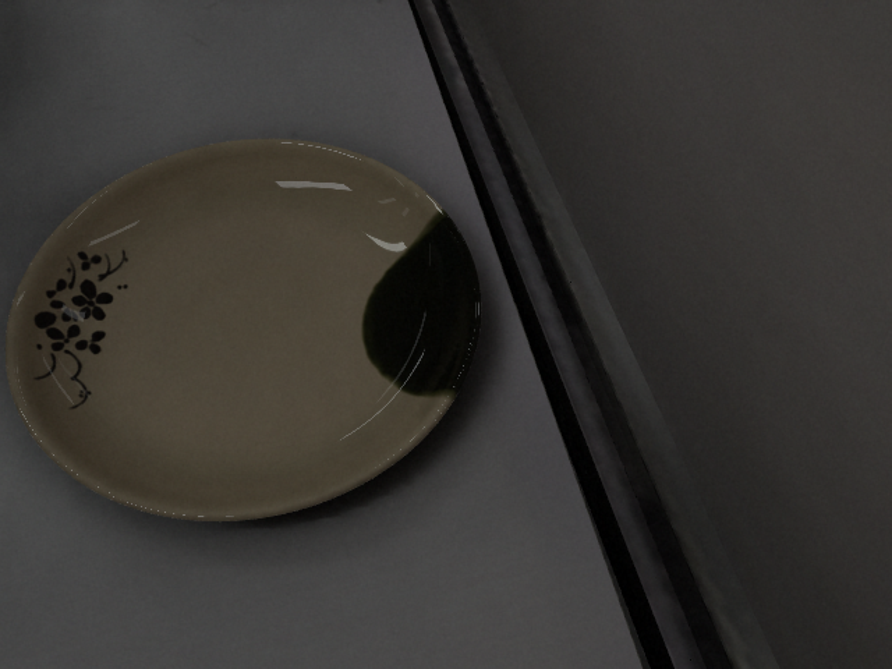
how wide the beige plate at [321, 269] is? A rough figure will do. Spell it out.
Six inches.
